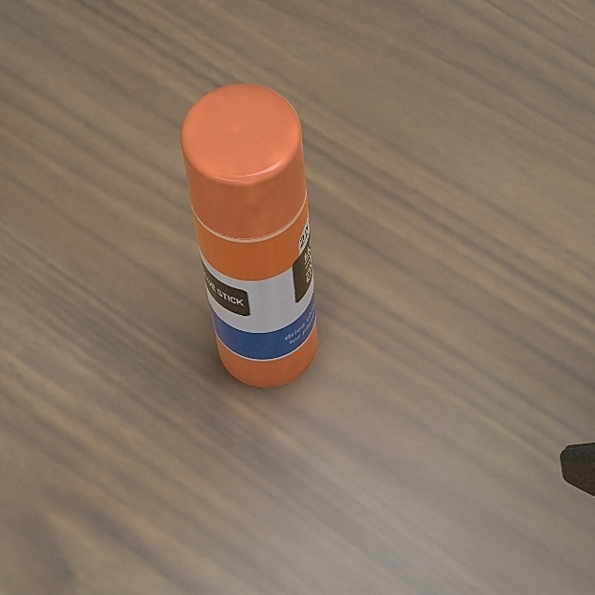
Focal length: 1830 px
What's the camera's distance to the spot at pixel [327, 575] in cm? 46.7cm
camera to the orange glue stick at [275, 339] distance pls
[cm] 46.8cm
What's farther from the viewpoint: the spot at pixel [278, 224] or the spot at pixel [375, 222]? The spot at pixel [375, 222]
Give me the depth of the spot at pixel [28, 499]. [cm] 48.0cm
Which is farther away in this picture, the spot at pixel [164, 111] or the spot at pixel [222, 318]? The spot at pixel [164, 111]
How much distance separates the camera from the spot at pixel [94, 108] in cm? 53.9cm
